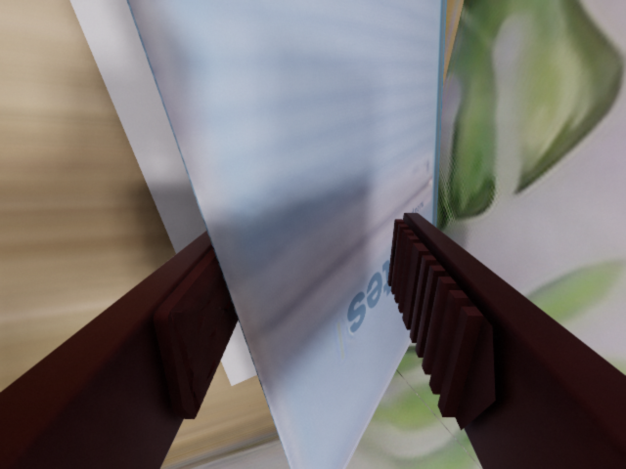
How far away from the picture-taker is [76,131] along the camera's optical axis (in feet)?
0.323

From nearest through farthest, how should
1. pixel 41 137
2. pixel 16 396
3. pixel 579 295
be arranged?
pixel 16 396, pixel 41 137, pixel 579 295

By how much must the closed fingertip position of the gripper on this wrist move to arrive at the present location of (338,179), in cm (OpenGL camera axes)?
(0.5, 2.1, 0.0)

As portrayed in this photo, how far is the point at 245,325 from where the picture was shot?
0.059 meters

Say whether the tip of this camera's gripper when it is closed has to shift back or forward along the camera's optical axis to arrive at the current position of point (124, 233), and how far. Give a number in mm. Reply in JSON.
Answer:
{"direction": "forward", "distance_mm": 37}

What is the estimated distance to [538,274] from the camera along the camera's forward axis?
6.15 inches

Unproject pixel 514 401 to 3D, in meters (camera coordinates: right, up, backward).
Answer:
(0.023, -0.019, -0.031)

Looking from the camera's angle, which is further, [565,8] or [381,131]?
[565,8]

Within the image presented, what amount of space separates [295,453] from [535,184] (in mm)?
166

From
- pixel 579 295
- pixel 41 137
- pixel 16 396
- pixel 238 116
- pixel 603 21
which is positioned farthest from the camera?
pixel 579 295

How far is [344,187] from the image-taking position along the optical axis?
0.082 metres

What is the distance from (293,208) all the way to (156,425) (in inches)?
1.82

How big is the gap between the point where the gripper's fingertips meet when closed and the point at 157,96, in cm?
8.5

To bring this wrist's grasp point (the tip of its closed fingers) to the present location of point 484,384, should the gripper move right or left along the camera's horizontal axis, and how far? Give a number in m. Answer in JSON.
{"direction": "right", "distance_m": 0.020}

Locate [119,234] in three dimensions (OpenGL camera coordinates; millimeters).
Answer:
(-82, 0, -115)

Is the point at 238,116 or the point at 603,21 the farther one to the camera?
the point at 603,21

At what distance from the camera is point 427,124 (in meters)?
0.133

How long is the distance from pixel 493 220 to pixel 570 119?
0.212 feet

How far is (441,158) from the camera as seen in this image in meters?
0.197

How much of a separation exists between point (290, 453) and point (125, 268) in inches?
3.94

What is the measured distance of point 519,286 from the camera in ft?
0.552

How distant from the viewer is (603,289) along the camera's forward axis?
0.425ft

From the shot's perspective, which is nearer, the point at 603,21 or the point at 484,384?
the point at 484,384

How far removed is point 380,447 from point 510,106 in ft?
0.767

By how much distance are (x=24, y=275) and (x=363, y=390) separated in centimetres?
14.7

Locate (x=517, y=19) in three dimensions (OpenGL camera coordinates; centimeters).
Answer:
(11.2, 11.8, -14.8)

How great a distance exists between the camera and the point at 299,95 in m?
0.061
